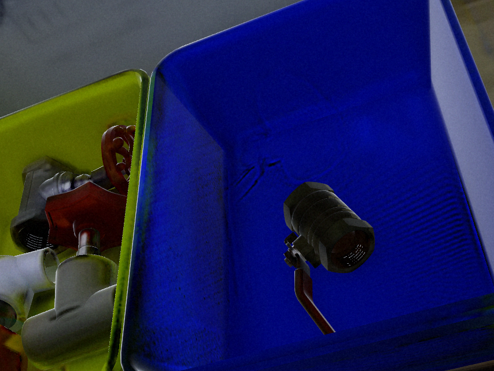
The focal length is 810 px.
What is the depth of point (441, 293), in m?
0.40
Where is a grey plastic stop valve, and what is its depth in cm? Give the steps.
Pixel: (85, 287)
Opposite edges: (62, 364), (84, 183)
Size in pixels = sqrt((84 - 62)^2 + (364 - 183)^2) = 182 px
True size: about 11.1 cm
Distance = focal length * true size / size in pixels = 810 * 11.1 / 182 = 49.4 cm
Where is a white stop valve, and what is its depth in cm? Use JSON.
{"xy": [0, 363], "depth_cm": 46.3}
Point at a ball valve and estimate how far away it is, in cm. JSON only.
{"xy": [305, 211], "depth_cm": 44.0}
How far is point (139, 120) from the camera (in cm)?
48.3
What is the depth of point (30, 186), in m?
0.56
